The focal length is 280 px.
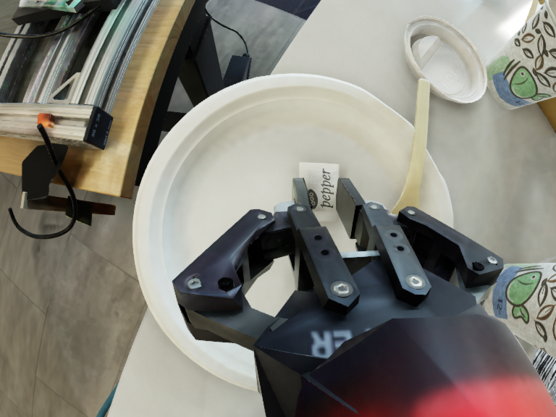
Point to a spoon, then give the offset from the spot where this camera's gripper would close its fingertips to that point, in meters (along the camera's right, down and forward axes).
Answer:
(413, 181), offset (0.068, -0.009, 0.002)

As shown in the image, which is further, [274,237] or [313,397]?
[274,237]

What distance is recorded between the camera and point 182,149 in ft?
0.564

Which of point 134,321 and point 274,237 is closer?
point 274,237

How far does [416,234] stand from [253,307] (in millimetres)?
118

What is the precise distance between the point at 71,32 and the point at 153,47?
0.116 m

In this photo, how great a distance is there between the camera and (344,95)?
0.585ft

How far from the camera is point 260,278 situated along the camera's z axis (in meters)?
0.188

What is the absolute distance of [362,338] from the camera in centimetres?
4.8

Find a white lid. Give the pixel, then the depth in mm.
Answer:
(460,69), 210 mm

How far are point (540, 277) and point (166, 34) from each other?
0.437 m

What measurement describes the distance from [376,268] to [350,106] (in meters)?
0.126

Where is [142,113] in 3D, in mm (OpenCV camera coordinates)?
(-146, -103, 268)

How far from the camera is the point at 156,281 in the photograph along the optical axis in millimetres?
164

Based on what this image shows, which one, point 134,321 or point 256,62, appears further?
point 256,62

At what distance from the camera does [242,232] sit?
0.113 metres

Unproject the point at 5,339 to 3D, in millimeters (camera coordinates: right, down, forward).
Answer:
(-1554, 745, 927)

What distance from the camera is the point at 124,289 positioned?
1.004 metres

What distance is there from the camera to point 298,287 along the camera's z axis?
0.117 meters
